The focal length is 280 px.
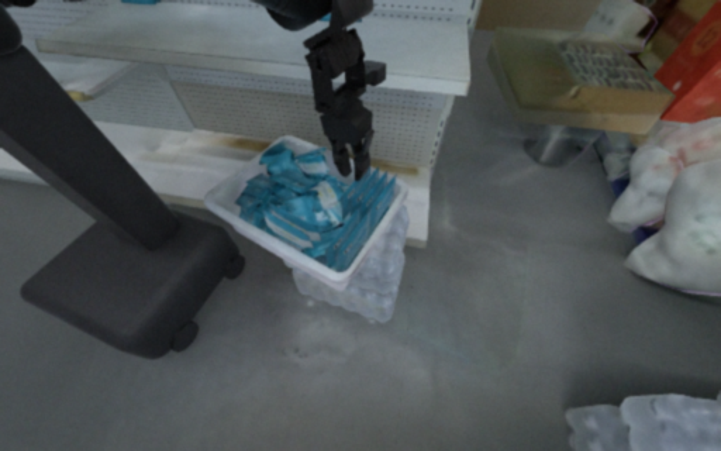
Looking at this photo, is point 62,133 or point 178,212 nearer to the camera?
point 62,133

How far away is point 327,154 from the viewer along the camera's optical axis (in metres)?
0.76

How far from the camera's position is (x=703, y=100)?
3.600ft

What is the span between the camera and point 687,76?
1.10m

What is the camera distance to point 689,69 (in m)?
1.10

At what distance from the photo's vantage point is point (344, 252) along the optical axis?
1.776 feet

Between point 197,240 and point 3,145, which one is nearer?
point 3,145

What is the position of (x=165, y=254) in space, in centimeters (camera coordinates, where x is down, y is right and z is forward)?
(9.5, -64.0, 90.4)

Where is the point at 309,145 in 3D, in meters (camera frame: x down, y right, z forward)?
(-0.225, -0.145, 0.779)

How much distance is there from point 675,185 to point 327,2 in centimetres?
139.5

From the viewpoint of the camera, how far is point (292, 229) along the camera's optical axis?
0.58 metres

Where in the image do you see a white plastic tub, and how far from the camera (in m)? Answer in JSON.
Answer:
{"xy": [235, 183], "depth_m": 0.713}

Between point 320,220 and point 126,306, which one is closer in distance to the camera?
point 320,220

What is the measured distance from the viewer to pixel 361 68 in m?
0.47

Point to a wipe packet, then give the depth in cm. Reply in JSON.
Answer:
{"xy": [287, 164], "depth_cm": 77.5}

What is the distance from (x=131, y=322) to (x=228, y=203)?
0.45m

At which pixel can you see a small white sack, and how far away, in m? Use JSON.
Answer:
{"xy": [647, 203], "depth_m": 1.148}

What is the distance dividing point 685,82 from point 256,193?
1690mm

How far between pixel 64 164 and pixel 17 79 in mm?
172

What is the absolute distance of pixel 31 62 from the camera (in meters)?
0.53
